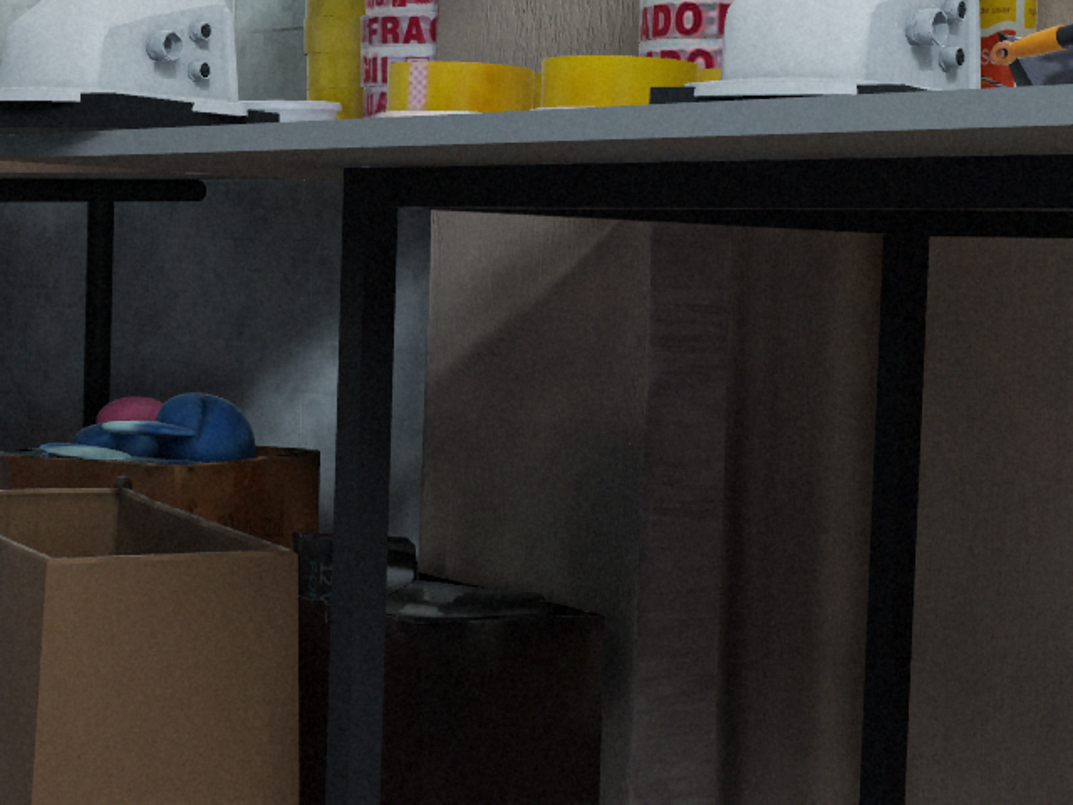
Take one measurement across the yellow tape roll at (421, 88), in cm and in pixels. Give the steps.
Actual span ~ 12.6 cm
Edges: (387, 87), (532, 87)
Span in the image = 532 - 387 = 145 px
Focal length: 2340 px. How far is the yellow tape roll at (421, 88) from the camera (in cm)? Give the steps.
Distance from the camera = focal length * actual span / span in the image = 2340 * 12.6 / 145 = 203.3 cm
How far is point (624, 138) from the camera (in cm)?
126.9
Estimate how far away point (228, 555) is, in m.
2.00
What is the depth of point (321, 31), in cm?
274.6
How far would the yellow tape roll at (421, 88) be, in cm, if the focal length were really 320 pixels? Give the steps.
Distance from the camera = focal length * actual span / span in the image = 320 * 12.6 / 145 = 27.8 cm
